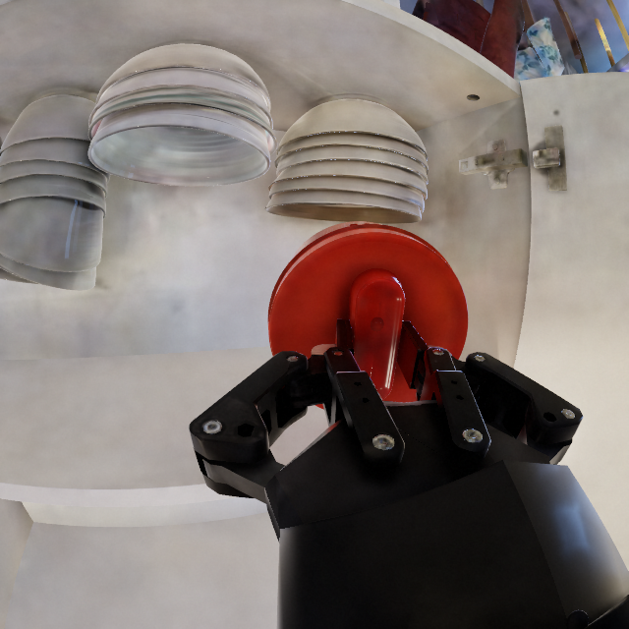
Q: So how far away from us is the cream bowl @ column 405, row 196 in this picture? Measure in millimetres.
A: 273 mm
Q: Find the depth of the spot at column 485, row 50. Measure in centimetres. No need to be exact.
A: 77 cm
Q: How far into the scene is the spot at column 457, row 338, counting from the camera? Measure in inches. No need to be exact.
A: 7 in
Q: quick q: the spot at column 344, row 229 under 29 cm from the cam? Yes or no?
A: yes
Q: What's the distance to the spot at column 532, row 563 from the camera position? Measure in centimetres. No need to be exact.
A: 2 cm
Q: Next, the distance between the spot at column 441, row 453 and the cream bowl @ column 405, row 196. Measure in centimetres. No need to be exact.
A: 26 cm
